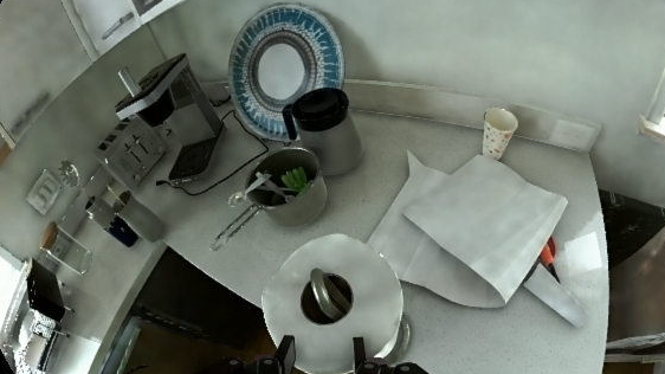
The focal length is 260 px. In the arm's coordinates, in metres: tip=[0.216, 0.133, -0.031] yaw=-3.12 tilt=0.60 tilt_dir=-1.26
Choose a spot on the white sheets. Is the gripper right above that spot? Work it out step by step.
White sheets: at (437, 247)
Where the gripper would land: (327, 348)
Offset right in the picture ≈ 0.143 m
Offset up in the picture ≈ 0.192 m
Picture right, in the arm's axes = (cos(yaw), sin(yaw)) = (cos(-3.12), sin(-3.12)) = (-1.000, -0.022)
Picture up, in the arm's axes = (-sin(yaw), cos(yaw)) = (0.022, -1.000)
Move = offset right * picture right + offset up * picture up = 0.143 * (-1.000, -0.022) + 0.192 * (0.022, -1.000) = (-0.139, -0.195) m
Target = tip + move = (0.216, 0.133) + (-0.139, -0.195) = (0.077, -0.062) m
Distance to move = sqrt((-0.139)^2 + (-0.195)^2) = 0.239 m
Lined up (within 0.02 m)? 0.239 >= 0.02, so no
